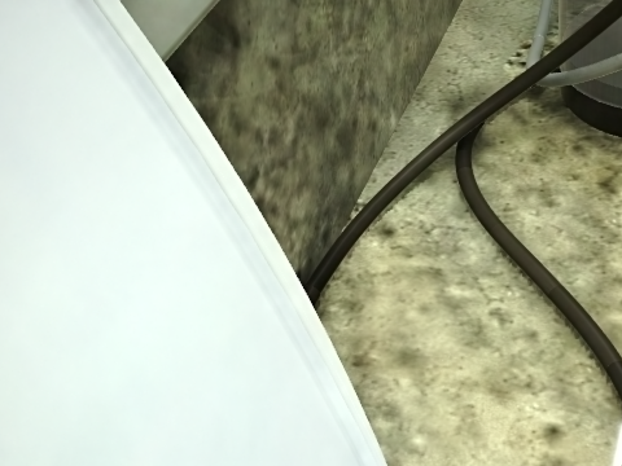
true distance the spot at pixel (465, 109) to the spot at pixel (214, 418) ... 30 cm
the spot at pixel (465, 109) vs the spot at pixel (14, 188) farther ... The spot at pixel (465, 109)
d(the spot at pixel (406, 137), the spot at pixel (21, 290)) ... 32 cm
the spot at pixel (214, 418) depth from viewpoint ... 18 cm
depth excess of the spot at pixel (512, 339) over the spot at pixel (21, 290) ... 19 cm
